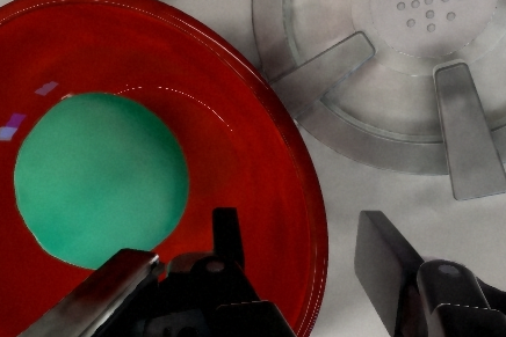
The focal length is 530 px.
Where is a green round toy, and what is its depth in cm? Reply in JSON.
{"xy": [66, 178], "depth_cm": 17.2}
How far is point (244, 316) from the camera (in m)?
0.094
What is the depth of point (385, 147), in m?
0.203
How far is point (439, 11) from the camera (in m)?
0.182
